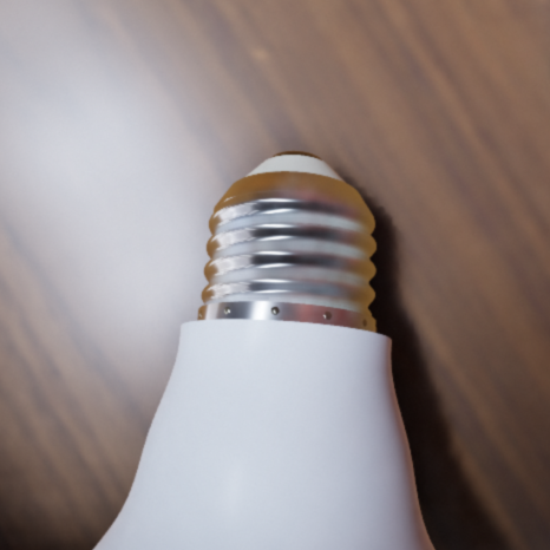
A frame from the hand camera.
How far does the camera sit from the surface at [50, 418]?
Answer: roughly 0.098m
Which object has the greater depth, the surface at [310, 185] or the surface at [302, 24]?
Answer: the surface at [302, 24]
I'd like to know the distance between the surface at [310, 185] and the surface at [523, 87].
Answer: roughly 0.046m
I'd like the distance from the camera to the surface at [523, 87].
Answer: roughly 0.089m
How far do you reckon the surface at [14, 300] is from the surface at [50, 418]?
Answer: roughly 0.023m
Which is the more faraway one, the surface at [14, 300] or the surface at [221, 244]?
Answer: the surface at [14, 300]
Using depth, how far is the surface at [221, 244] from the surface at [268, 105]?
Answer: roughly 0.032m
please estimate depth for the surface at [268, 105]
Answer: roughly 0.092m
